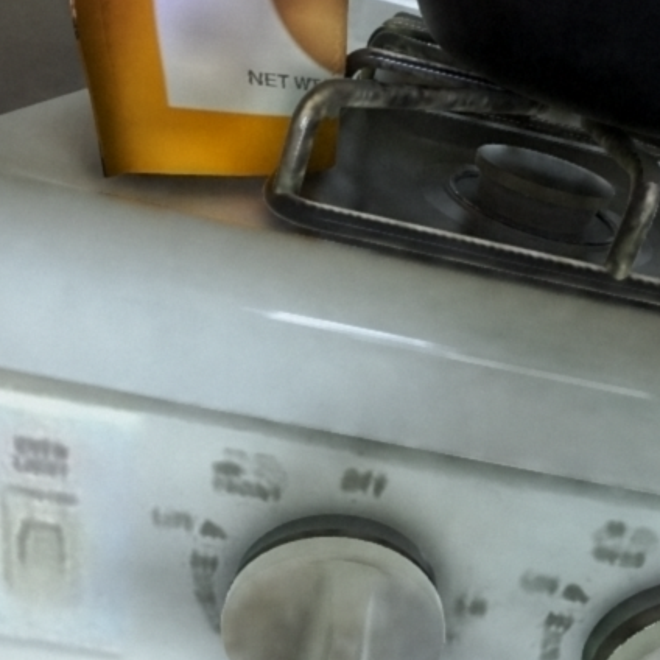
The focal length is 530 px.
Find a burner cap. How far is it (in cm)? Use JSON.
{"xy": [559, 175], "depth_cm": 23.1}
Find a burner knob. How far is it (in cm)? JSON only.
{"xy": [304, 586], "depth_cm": 11.2}
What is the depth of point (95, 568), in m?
0.129
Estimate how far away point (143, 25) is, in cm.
13.1
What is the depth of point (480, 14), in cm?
16.7
